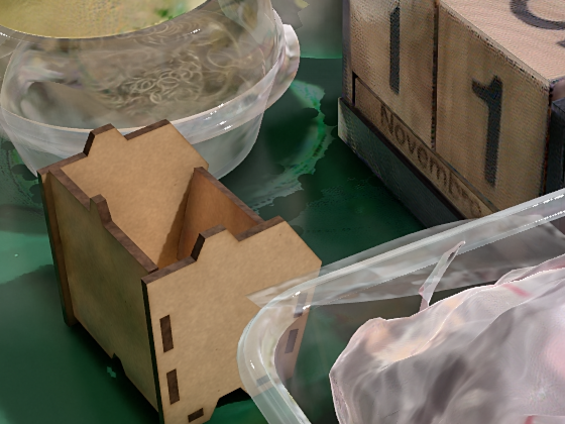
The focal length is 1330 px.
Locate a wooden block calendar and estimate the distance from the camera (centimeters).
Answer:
[372, 147], 44.1 centimeters

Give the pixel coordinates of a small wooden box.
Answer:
(180, 332)

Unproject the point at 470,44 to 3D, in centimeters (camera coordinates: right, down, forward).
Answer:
(5.2, -4.6, 36.5)

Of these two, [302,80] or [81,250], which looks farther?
[302,80]

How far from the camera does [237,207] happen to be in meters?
0.374

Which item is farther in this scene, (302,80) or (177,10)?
(302,80)

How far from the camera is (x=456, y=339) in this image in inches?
11.31

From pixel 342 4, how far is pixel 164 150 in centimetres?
10.3

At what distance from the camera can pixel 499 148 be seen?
0.369m

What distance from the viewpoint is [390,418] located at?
28.4 cm

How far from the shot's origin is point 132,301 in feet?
1.119

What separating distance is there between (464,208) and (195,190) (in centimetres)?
8.1

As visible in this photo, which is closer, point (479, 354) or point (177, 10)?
point (479, 354)

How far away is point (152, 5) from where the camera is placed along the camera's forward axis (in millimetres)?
390

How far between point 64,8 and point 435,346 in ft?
0.529

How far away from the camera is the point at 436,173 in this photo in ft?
1.347

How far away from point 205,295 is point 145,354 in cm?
2.7

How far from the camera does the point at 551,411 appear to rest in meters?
0.254

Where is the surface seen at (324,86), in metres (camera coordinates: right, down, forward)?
(0.015, -0.046, 0.492)
